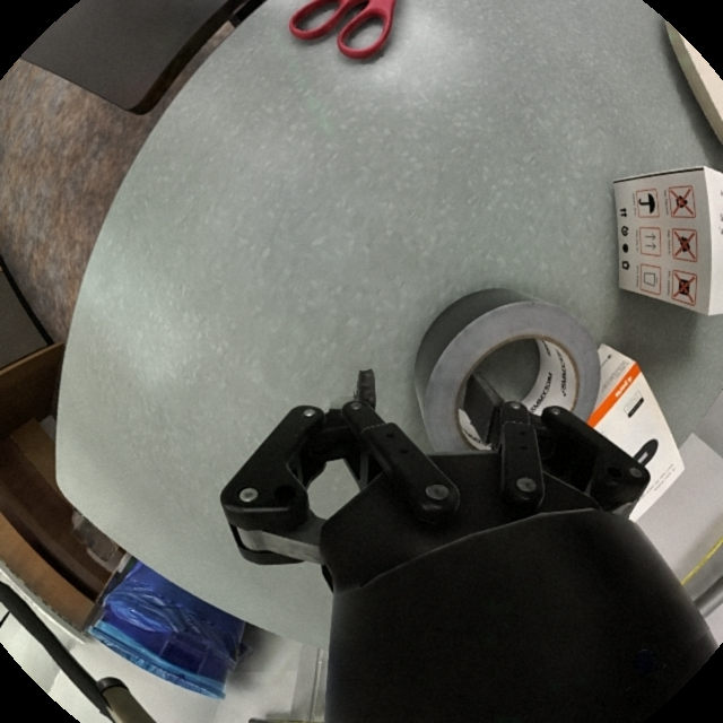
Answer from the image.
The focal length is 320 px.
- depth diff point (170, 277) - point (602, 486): 4.8 inches.
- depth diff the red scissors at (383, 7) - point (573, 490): 1.5 inches.
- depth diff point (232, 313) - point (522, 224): 1.2 inches.
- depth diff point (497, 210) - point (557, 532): 5.4 inches.
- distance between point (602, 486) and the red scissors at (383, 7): 11.3 inches.
